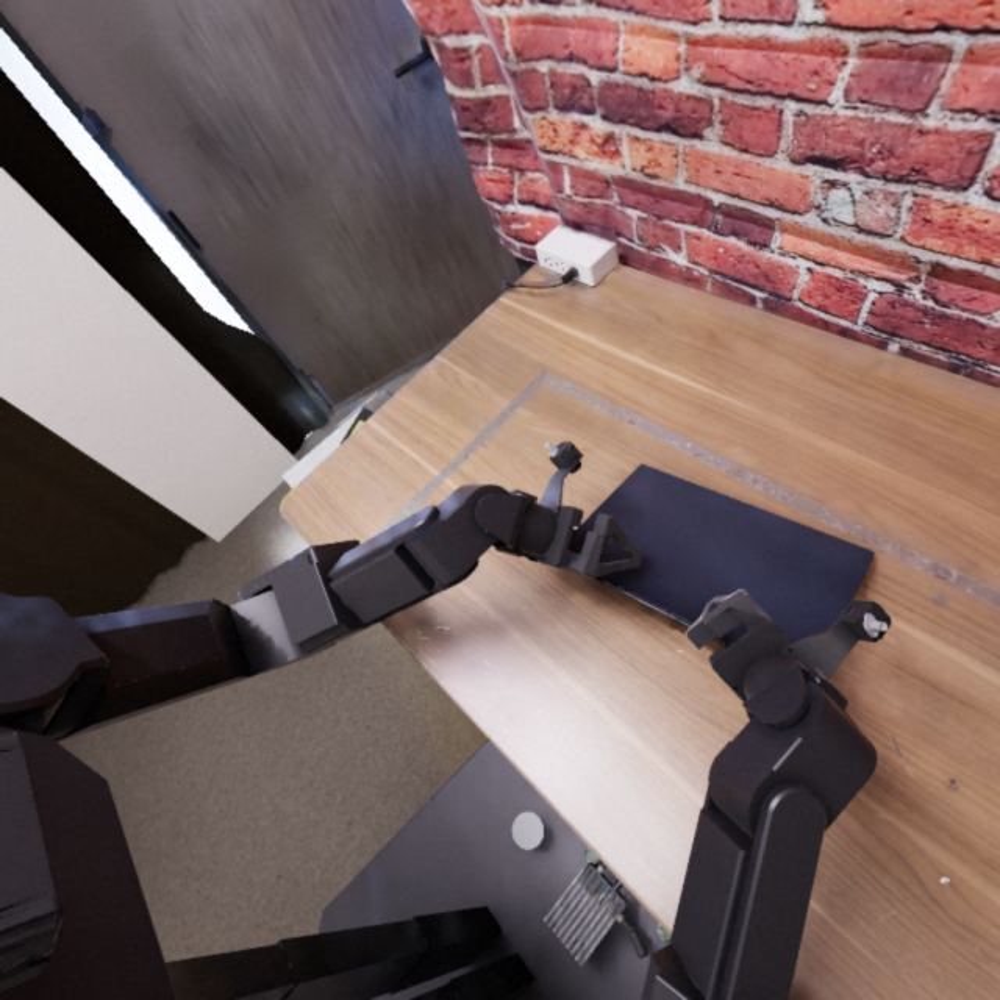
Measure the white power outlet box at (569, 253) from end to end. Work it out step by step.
Actual span: about 14.8 cm
Edge pixels: (539, 243), (613, 268)
Apparent span = sqrt((613 - 539)^2 + (268 - 243)^2) = 78 px
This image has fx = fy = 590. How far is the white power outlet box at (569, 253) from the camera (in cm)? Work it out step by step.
Distance from the camera = focal length * actual span / apparent span = 590 * 14.8 / 78 = 111.9 cm
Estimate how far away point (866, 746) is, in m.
0.417
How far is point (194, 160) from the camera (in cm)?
165.4
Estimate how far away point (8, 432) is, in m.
1.673
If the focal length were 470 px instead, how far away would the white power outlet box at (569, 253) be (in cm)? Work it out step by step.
Distance from the camera = focal length * actual span / apparent span = 470 * 14.8 / 78 = 89.2 cm
